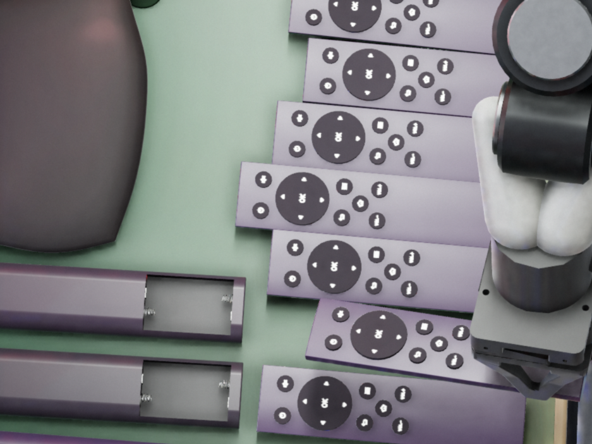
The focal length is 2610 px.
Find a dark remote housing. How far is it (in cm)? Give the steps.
Position in the image: (24, 390)
Edges: (117, 422), (121, 354)
Apparent size = sqrt((121 - 117)**2 + (422 - 354)**2) = 68 px
Real size ~ 4.3 cm
Depth = focal length * real size / apparent size = 2610 * 4.3 / 68 = 165.0 cm
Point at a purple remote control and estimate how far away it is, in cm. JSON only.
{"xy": [421, 357], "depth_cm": 156.3}
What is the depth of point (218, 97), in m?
1.69
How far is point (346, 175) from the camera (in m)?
1.67
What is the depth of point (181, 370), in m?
1.65
